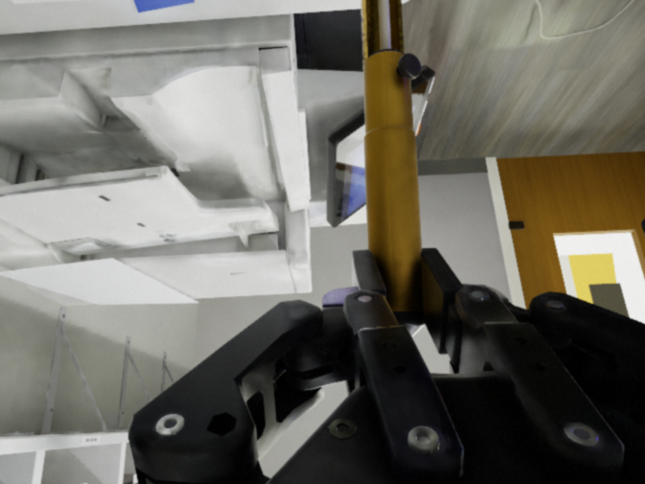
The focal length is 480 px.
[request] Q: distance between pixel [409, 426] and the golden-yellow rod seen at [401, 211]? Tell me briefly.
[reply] It's about 3.8 inches.
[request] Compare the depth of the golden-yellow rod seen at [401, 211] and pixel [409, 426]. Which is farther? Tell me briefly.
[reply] It would be the golden-yellow rod seen at [401, 211].
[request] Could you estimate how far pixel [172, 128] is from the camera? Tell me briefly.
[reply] Maybe 22.1 inches.
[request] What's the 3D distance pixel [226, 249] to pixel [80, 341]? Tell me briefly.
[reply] Approximately 28.7 inches.
